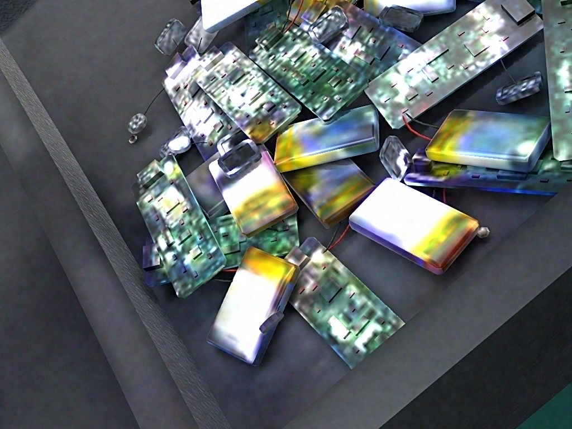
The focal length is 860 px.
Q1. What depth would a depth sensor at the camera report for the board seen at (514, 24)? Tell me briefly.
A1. About 252 mm.

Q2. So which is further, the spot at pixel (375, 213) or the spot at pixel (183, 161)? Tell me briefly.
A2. the spot at pixel (183, 161)

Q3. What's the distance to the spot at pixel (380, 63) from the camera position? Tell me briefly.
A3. I'd say 269 mm.

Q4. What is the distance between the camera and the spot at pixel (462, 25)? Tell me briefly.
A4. Somewhere near 257 mm.

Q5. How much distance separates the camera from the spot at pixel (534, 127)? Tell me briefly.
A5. Around 228 mm.

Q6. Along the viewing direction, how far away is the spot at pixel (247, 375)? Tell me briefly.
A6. 246 mm from the camera.

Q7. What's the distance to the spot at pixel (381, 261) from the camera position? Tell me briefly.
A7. 243 mm, roughly.

